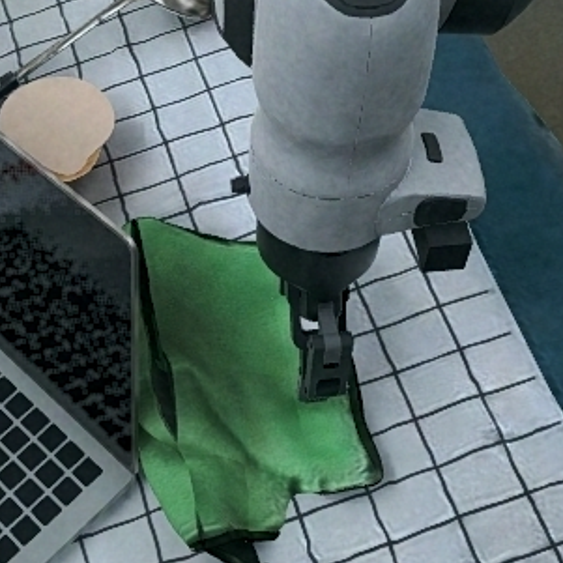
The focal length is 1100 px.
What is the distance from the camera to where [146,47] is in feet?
3.113

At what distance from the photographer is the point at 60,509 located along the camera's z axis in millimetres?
717

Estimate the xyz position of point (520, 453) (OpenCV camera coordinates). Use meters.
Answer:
(0.155, 0.112, 0.711)

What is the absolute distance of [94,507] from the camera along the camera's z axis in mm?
716

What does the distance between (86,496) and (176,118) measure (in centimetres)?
33.2

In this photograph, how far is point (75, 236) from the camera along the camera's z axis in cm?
62.0

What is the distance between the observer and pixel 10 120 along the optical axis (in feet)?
2.760

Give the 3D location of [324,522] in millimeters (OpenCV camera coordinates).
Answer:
(28, 156, 699)

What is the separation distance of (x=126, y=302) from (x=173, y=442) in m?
0.113

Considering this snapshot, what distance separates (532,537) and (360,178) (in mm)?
265

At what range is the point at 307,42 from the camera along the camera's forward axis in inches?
19.61

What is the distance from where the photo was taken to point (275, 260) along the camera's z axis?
2.121ft

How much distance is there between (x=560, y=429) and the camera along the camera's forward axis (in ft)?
2.340

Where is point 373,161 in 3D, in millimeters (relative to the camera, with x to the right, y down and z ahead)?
(46, -60, 563)

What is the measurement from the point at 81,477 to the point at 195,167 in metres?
0.271

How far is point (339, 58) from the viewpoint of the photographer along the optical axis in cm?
49.9
